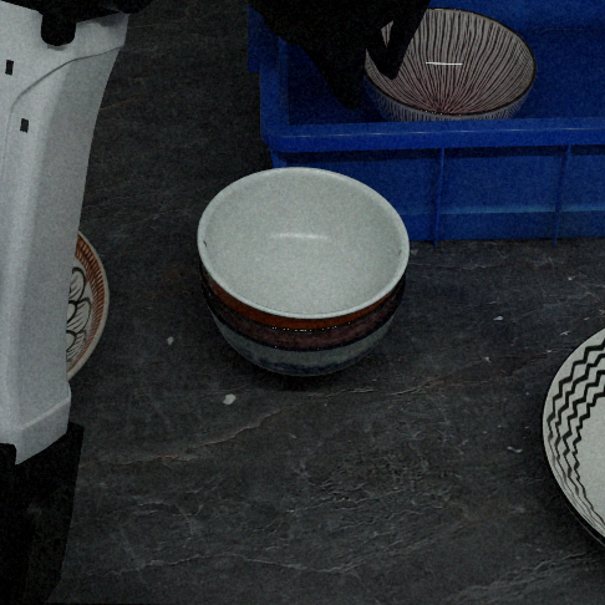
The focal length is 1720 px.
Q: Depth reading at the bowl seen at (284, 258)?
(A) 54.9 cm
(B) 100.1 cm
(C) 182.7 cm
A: B
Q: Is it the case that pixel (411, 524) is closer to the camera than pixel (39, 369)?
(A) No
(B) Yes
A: A
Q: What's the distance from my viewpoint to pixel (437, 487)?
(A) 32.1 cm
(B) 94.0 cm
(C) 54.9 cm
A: B
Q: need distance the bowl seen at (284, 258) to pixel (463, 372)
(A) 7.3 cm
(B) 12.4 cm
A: B
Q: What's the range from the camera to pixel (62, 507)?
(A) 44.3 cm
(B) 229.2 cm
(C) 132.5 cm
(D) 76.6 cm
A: D
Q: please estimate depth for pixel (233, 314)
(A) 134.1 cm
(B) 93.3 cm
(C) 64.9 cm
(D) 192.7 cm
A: B
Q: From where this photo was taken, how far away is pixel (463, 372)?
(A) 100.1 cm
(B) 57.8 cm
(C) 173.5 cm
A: A
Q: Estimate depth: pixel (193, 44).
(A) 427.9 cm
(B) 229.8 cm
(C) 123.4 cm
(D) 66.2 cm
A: C
